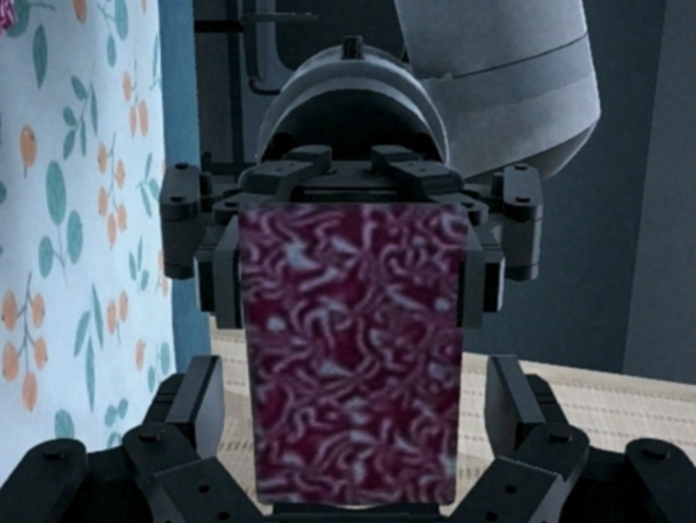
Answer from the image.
**Given 100 cm, is the spot at pixel [114, 186] nearer the camera than that? Reply YES or NO.**
YES

**How far off is the card at [379, 326] from the spot at pixel [139, 214]? Tell me briefly.**
Around 47.3 cm, point to point.

**The card at [379, 326] — depth? Tell me briefly.**
Approximately 21.1 cm.

**Measure how far the spot at pixel [114, 186] and the spot at pixel [16, 209] are from each other. Tell me briefly.**
Roughly 16.8 cm.

**does the camera sit more than 19 cm from the spot at pixel [26, 331]
Reply YES or NO.**
YES

**Depth to the spot at pixel [16, 209], please. Tell me briefly.**
Looks like 41.3 cm.

**Has the spot at pixel [71, 227] got more than 21 cm of space between it and the camera? Reply YES or NO.**
YES

